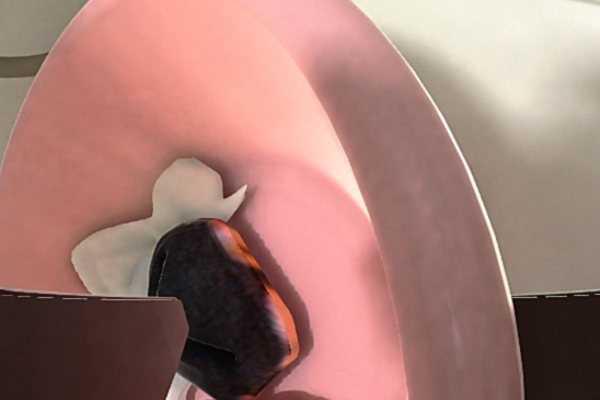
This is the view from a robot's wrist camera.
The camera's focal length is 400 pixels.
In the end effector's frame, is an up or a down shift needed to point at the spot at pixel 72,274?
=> Down
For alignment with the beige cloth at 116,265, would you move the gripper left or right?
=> Left
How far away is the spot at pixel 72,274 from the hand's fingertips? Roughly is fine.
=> 22 centimetres
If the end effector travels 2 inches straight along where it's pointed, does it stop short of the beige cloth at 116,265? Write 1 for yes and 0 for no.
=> 1
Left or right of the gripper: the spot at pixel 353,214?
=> Right
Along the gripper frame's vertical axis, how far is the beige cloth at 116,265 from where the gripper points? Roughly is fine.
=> 8 centimetres down
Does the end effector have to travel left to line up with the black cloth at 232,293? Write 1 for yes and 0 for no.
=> 1
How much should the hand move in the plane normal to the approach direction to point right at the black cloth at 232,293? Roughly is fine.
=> 4 centimetres left / 5 centimetres down
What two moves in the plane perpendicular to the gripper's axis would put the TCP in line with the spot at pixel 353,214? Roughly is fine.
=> 1 centimetre right / 2 centimetres down
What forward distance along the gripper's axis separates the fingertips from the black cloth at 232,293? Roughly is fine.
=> 6 centimetres
